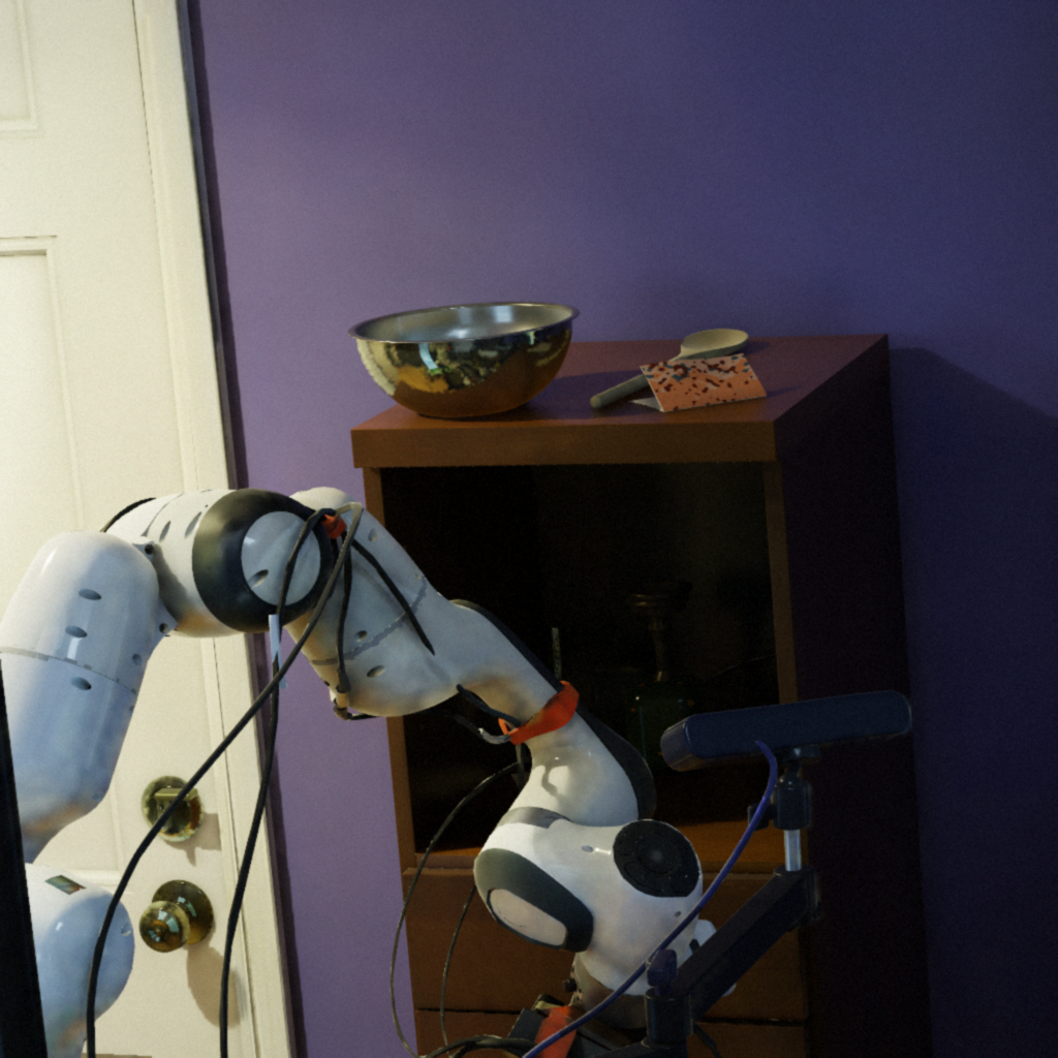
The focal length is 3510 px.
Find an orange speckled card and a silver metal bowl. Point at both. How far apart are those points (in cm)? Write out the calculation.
Orange speckled card: at (691, 390), depth ≈ 291.9 cm
Silver metal bowl: at (403, 346), depth ≈ 290.8 cm
Difference in the image plane ≈ 24.2 cm
Depth difference = 291.9 - 290.8 = 1.1 cm
Total distance = √(difference in the image plane² + depth difference²) = √(24.2² + 1.1²) = 24.2 cm
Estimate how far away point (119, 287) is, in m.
3.45
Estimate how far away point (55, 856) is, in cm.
363.9
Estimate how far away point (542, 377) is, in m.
2.94
